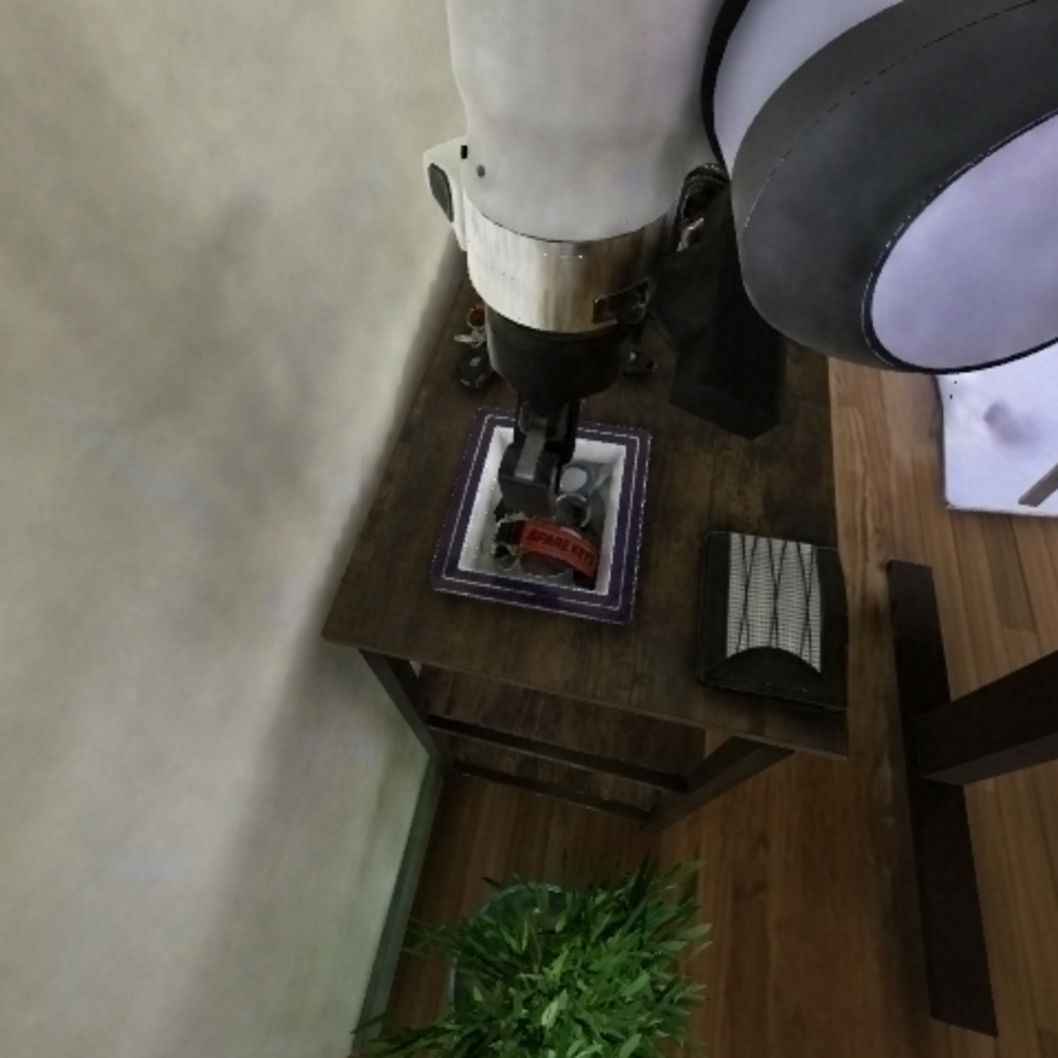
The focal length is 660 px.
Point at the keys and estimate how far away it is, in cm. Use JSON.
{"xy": [516, 536], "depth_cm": 46.8}
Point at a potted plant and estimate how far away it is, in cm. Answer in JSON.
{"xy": [549, 955], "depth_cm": 78.9}
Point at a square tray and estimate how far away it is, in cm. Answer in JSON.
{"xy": [521, 589], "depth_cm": 46.1}
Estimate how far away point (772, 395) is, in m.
0.259
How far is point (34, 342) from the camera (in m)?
0.218
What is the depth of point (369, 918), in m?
0.802
